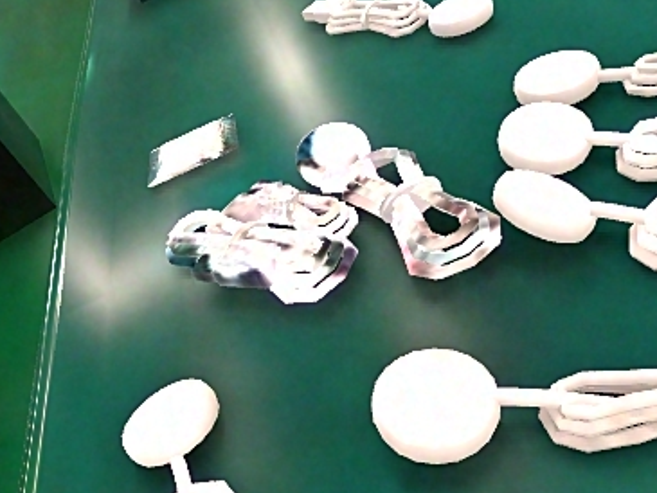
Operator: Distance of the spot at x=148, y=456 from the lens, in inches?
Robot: About 6.2 inches from the camera.
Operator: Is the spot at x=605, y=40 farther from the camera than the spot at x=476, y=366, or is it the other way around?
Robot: The spot at x=605, y=40 is farther.
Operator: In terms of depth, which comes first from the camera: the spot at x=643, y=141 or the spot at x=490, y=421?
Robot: The spot at x=490, y=421 is nearer.
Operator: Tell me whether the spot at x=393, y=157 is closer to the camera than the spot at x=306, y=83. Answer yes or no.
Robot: yes
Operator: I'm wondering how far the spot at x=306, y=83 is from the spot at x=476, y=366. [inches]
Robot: Just about 8.0 inches.
